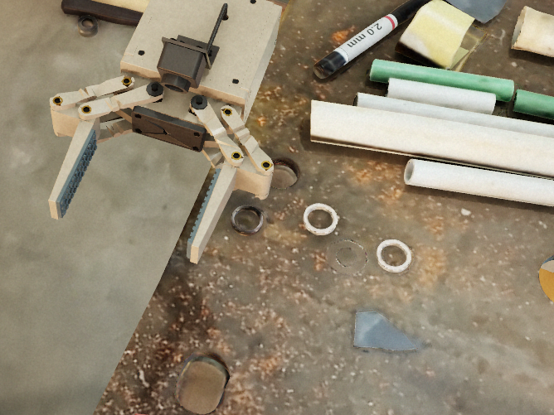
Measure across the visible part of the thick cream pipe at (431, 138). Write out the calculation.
True span ≈ 3.3 cm
Opposite edges: (429, 158), (435, 118)
Span in pixels = √((435 - 429)² + (158 - 118)²) = 40 px
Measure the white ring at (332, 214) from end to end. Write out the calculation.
True span ≈ 2.8 cm
Opposite edges: (302, 219), (337, 219)
Span in pixels = 337 - 302 = 35 px
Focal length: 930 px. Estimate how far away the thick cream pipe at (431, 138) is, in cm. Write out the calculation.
Depth = focal length × true span / span in pixels = 930 × 3.3 / 40 = 76.7 cm
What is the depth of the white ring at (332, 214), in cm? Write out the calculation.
Depth = focal length × true span / span in pixels = 930 × 2.8 / 35 = 74.4 cm
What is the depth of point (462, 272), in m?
0.72
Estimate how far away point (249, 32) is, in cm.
58.6
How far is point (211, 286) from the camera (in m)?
0.70
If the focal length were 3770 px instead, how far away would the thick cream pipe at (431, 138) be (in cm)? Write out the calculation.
Depth = focal length × true span / span in pixels = 3770 × 3.3 / 40 = 311.0 cm
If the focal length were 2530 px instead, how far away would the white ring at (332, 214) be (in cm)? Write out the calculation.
Depth = focal length × true span / span in pixels = 2530 × 2.8 / 35 = 202.4 cm
